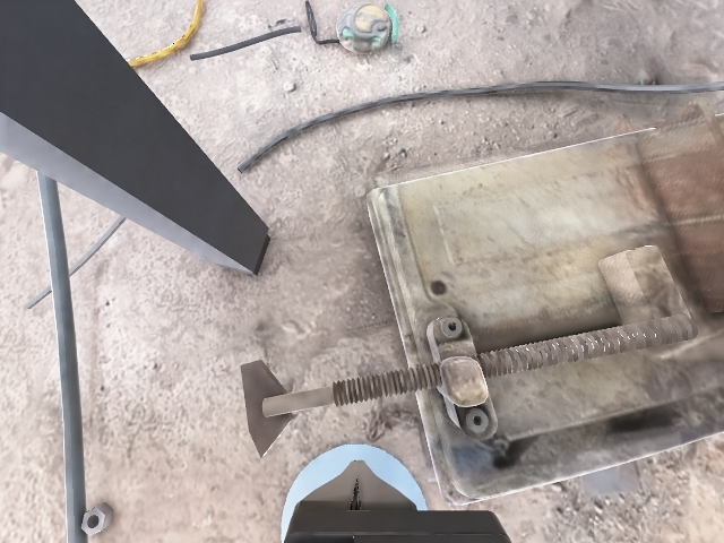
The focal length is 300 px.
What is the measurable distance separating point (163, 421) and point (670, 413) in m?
0.379

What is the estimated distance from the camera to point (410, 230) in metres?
0.231

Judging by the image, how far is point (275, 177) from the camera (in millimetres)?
319

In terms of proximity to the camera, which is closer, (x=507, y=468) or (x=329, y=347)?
(x=507, y=468)

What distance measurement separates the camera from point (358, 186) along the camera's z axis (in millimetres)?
314

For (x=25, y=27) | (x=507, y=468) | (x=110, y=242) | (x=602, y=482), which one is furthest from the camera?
(x=110, y=242)

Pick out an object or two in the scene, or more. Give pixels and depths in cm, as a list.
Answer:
- small grey nut (89,516): 23.8 cm

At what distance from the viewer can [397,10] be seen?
37.1 cm

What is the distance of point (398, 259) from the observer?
230 mm

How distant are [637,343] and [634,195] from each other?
0.451ft

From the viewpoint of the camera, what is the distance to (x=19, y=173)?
1.075ft

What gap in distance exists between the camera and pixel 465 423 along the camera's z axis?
6.49 inches

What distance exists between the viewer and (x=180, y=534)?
0.242 meters

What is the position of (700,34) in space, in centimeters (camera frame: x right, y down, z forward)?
(39.2, -27.4, 35.0)

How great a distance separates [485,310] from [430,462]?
0.139 meters

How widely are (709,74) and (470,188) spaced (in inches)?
13.84

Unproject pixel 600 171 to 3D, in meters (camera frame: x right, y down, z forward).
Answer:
(0.190, -0.080, 0.242)

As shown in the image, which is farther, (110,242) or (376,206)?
(110,242)
